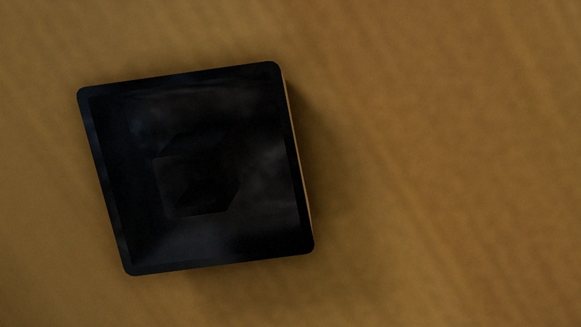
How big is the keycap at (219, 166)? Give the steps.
Physical size ≈ 1.8 cm
Edges: (100, 183), (298, 155)
Size in the image = sqrt((298 - 100)^2 + (183 - 155)^2) = 200 px
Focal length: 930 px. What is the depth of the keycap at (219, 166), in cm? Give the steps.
Distance = focal length * physical size / size in the image = 930 * 1.8 / 200 = 8.4 cm
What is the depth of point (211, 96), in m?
0.086
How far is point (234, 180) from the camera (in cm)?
8.5
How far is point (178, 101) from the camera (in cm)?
8.6
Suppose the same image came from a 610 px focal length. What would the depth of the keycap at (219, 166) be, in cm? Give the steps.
Distance = focal length * physical size / size in the image = 610 * 1.8 / 200 = 5.5 cm
